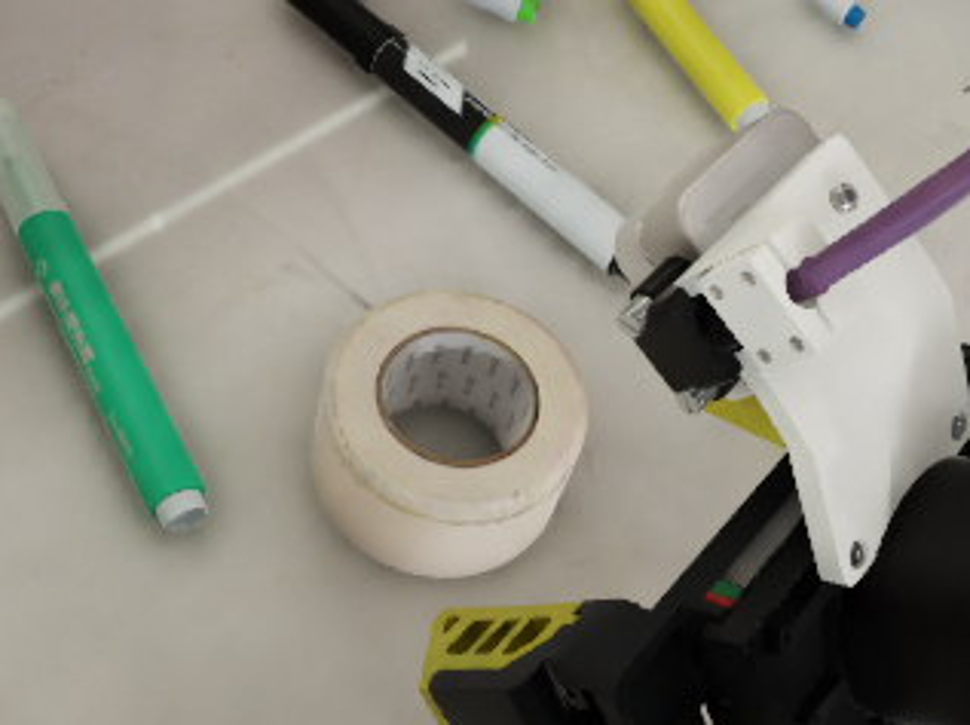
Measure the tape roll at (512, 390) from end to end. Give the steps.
True size ≈ 7.8 cm
Edge pixels: (382, 562), (503, 300)
Apparent size = √((503 − 382)² + (562 − 300)²) = 289 px
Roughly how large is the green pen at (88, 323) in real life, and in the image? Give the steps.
True size ≈ 9.8 cm
Edge pixels: (33, 214), (189, 525)
Apparent size = √((189 − 33)² + (525 − 214)²) = 348 px
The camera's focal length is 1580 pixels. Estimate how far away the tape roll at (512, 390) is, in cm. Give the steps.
Distance from the camera = focal length × true size ÷ apparent size = 1580 × 7.8 ÷ 289 = 42.6 cm
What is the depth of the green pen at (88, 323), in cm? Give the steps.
Distance from the camera = focal length × true size ÷ apparent size = 1580 × 9.8 ÷ 348 = 44.5 cm
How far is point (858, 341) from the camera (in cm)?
29.7
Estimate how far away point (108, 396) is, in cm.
41.2
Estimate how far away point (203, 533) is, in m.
0.41
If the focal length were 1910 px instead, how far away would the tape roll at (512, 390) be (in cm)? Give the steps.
Distance from the camera = focal length × true size ÷ apparent size = 1910 × 7.8 ÷ 289 = 51.6 cm
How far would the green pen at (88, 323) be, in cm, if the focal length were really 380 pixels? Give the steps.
Distance from the camera = focal length × true size ÷ apparent size = 380 × 9.8 ÷ 348 = 10.7 cm
